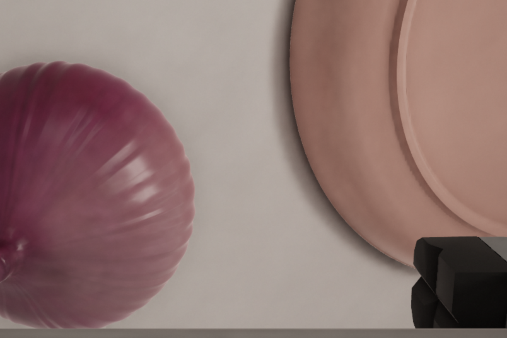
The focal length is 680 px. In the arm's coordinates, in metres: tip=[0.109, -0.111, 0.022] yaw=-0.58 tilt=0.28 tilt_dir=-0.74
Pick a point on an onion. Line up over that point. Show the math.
Onion: at (89, 151)
Where the gripper would land: (137, 184)
Error right in the image ≈ -0.012 m
Error up in the image ≈ 0.009 m
Image right, in the arm's axes = (cos(yaw), sin(yaw)) = (cos(-0.58), sin(-0.58)) = (0.836, -0.548)
Image up, in the arm's axes = (-sin(yaw), cos(yaw)) = (0.548, 0.836)
Move = error right × image right + error up × image up = -0.012 × (0.836, -0.548) + 0.009 × (0.548, 0.836) = (-0.005, 0.014) m
Goal = tip + move = (0.109, -0.111) + (-0.005, 0.014) = (0.104, -0.097) m
Distance to move = √((-0.005)² + 0.014²) = 0.015 m
Already lined up (within 0.02 m)? 0.015 < 0.02, so yes
